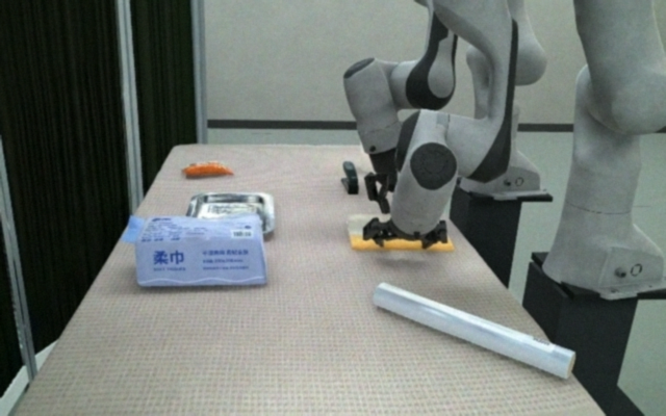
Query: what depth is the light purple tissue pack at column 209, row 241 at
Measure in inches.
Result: 37.8
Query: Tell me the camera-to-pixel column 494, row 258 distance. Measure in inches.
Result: 60.3
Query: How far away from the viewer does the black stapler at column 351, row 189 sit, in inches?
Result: 57.3
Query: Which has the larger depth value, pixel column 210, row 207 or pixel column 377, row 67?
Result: pixel column 210, row 207
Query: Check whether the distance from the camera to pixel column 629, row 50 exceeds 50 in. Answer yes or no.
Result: No
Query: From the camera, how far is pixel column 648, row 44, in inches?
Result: 33.8
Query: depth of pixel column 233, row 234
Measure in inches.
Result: 38.2
